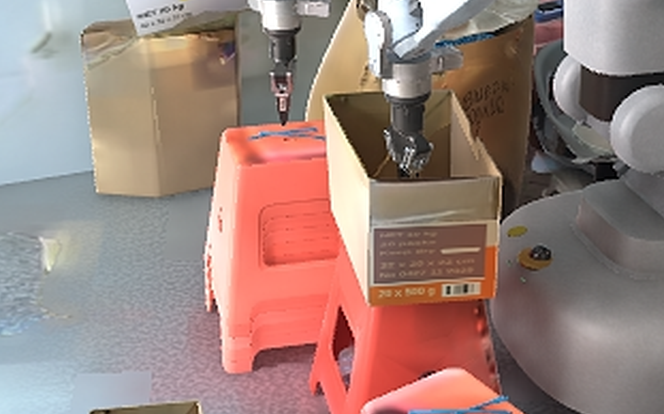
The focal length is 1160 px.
Prompt: Find the depth of the spot at <398, 348>. Give it in m. Tell me briefly.
Response: Roughly 1.88 meters from the viewpoint.

Prompt: Find the distance between the spot at <554, 301> and the camera. Give it in m. Tell me briefly.
Response: 2.01 meters from the camera.

Prompt: Can you tell me whether the spot at <323, 225> or the spot at <541, 80> is closer to the camera? Tell me briefly.
Response: the spot at <323, 225>

Prompt: ok so the spot at <475, 383> and the spot at <494, 122>, which one is further away from the camera in this shot
Tell me briefly.
Response: The spot at <494, 122> is deeper.

Prompt: What distance is the spot at <159, 56> from the camera at (m)? Tell me briefly.
Response: The depth is 2.75 meters.

Prompt: Judging from the image, how far is the spot at <159, 56> from the spot at <475, 383> (m)? Tell me briefly.
Response: roughly 1.37 meters

